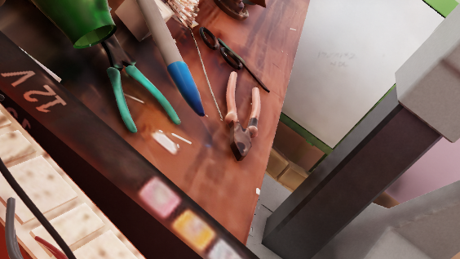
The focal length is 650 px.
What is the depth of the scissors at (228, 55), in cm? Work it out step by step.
Physical size: about 13.2 cm
Opposite edges: (199, 30), (267, 88)
Size in pixels = sqrt((267 - 199)^2 + (88 - 30)^2) = 89 px
Distance from the camera = focal length * physical size / size in pixels = 650 * 13.2 / 89 = 96.4 cm
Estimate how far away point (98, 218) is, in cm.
45.9
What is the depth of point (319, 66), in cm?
227.4
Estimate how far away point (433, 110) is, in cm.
134.3
